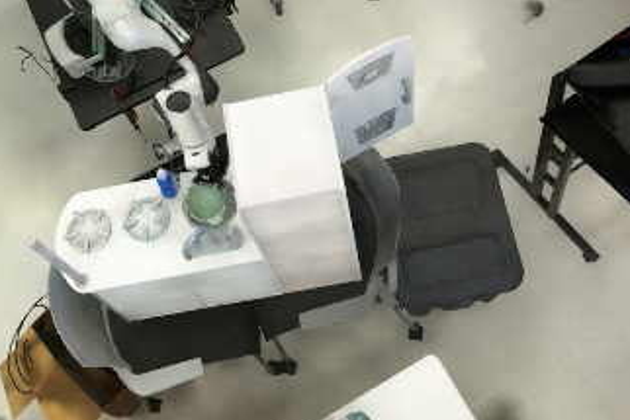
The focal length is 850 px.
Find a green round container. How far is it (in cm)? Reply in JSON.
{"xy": [200, 196], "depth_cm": 244.4}
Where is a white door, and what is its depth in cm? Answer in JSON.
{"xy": [372, 88], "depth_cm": 220.5}
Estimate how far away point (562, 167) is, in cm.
271.3
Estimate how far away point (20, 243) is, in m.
3.459
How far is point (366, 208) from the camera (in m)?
2.776
